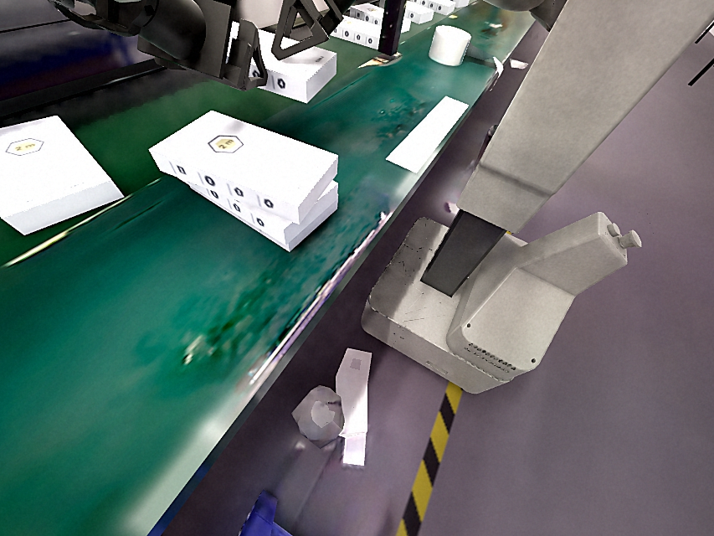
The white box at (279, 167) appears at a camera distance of 13.0 in.
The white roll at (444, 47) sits 31.3 in from the camera.
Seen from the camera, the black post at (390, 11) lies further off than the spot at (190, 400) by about 17.5 in.
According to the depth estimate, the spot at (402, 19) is 28.6 in from the camera.
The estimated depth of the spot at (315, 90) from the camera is 15.9 in.
